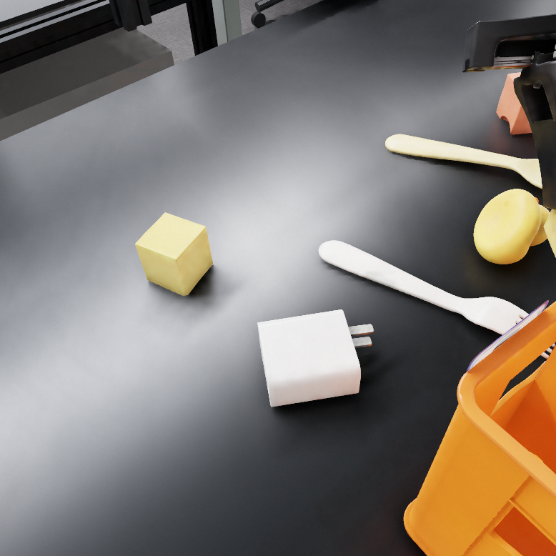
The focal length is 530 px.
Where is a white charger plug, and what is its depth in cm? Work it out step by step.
Position in the image: (299, 368)
Endpoints: (263, 364), (355, 350)
Size in the image = sqrt((355 - 263)**2 + (364 - 350)**2) = 93 px
Real size ~ 5.0 cm
Depth = focal length * real size / size in the image = 530 * 5.0 / 93 = 28.5 cm
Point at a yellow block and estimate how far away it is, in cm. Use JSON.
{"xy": [179, 249], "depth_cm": 33.7}
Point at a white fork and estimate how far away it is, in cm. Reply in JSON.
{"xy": [343, 253], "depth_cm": 36.5}
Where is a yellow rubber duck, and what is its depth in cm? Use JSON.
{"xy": [508, 224], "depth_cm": 33.3}
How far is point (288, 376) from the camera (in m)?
0.28
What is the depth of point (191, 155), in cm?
45.8
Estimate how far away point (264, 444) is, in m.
0.29
